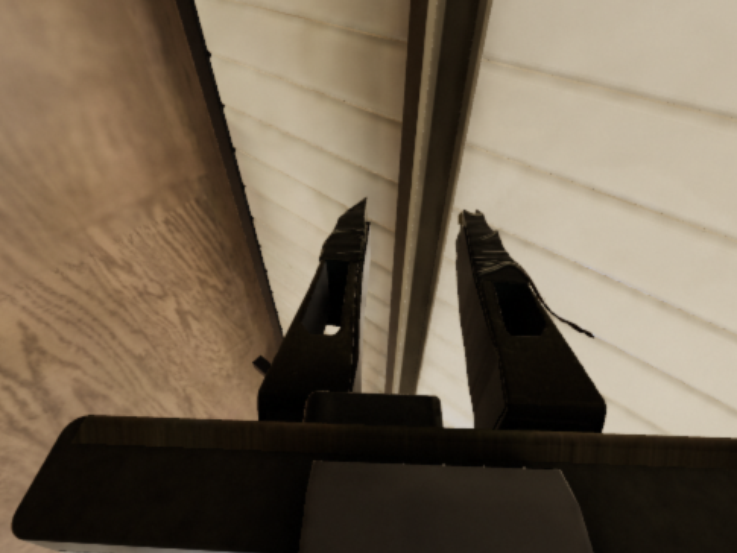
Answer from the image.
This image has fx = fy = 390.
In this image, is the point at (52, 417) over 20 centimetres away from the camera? Yes
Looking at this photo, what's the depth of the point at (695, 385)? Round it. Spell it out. Fourteen centimetres
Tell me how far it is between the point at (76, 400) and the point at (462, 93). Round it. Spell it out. Forty-six centimetres
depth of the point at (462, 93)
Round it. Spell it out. Thirteen centimetres
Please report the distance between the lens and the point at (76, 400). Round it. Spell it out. Forty centimetres
